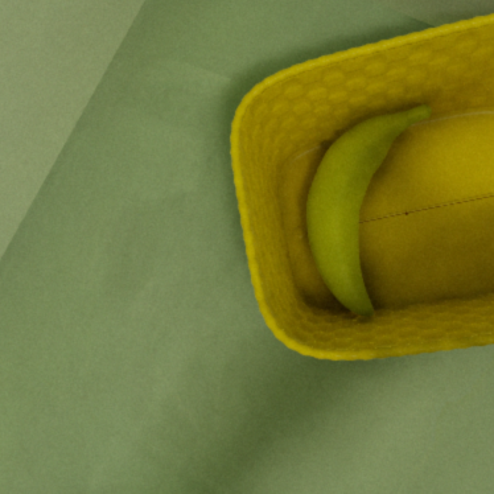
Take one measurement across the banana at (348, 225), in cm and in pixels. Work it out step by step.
Physical span ≈ 12.6 cm
Endpoints: (330, 290), (381, 115)
Apparent span = √((381 - 330)² + (290 - 115)²) = 182 px
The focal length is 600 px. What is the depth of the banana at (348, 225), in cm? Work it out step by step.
Depth = focal length × physical span / apparent span = 600 × 12.6 / 182 = 41.5 cm
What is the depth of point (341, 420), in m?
0.441
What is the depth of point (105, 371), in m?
0.493
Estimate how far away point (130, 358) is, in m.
0.489
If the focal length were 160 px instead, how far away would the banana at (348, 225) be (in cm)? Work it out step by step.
Depth = focal length × physical span / apparent span = 160 × 12.6 / 182 = 11.1 cm
